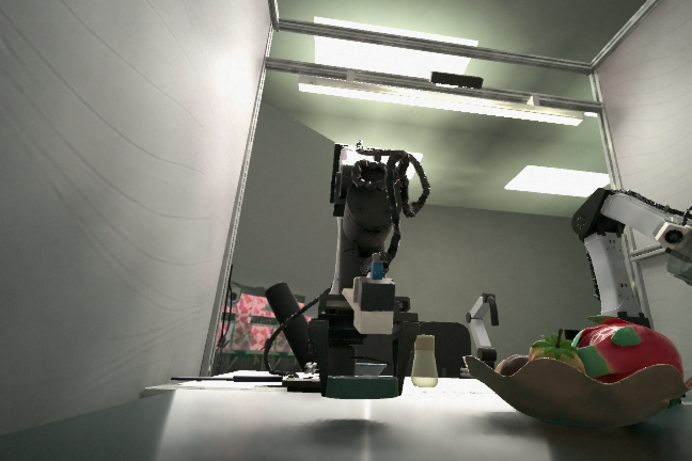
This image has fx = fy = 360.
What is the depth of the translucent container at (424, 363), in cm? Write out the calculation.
Actual size ~ 7.9 cm
Opposite edges: (424, 350), (424, 387)
Apparent size = 387 - 350 = 37 px
Distance = focal length * actual size / apparent size = 360 * 7.9 / 37 = 76.9 cm
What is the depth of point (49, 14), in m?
0.337
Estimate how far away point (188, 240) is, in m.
0.713
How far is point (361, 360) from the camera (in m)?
2.209
